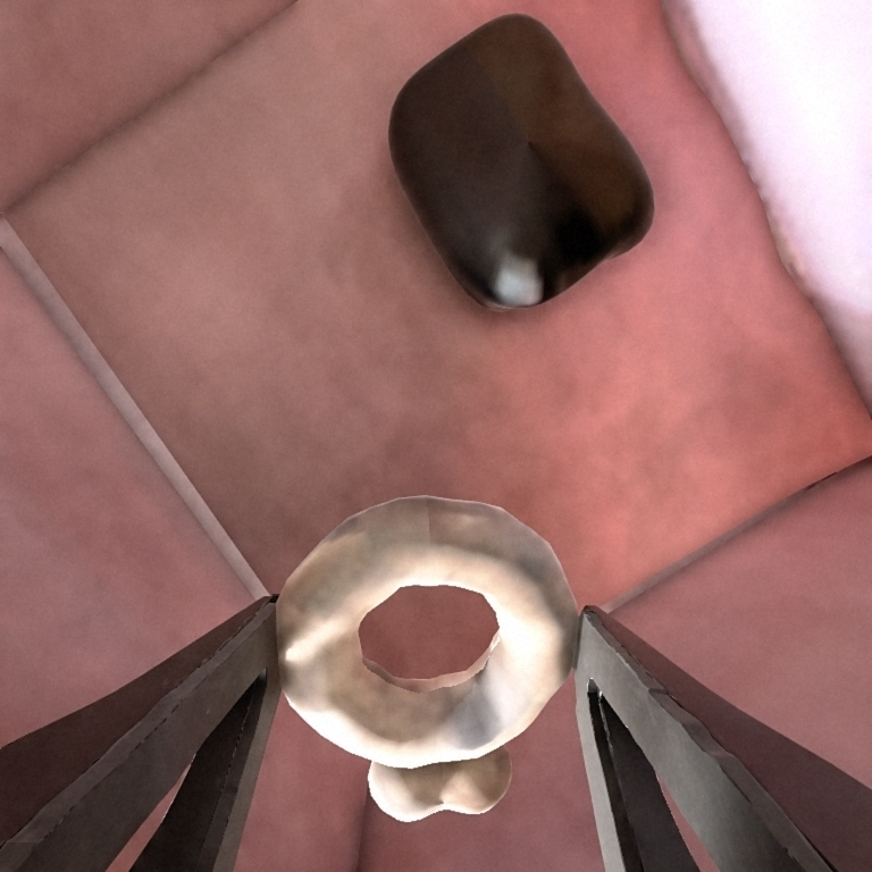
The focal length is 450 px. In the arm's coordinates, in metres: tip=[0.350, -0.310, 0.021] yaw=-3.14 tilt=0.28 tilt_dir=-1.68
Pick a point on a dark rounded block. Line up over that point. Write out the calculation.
Dark rounded block: at (485, 154)
Going straight down, the gripper lands at: (427, 494)
Offset right in the image ~ 0.015 m
Offset up in the image ~ 0.129 m
Image right, in the arm's axes = (cos(yaw), sin(yaw)) = (cos(-3.14), sin(-3.14)) = (-1.000, -0.002)
Image up, in the arm's axes = (-sin(yaw), cos(yaw)) = (0.002, -1.000)
Move = offset right * image right + offset up * image up = 0.015 * (-1.000, -0.002) + 0.129 * (0.002, -1.000) = (-0.015, -0.129) m
Goal = tip + move = (0.350, -0.310) + (-0.015, -0.129) = (0.335, -0.439) m
Length of the move = sqrt((-0.015)**2 + (-0.129)**2) = 0.130 m
Lined up before the move (within 0.02 m)? 0.130 >= 0.02, so no
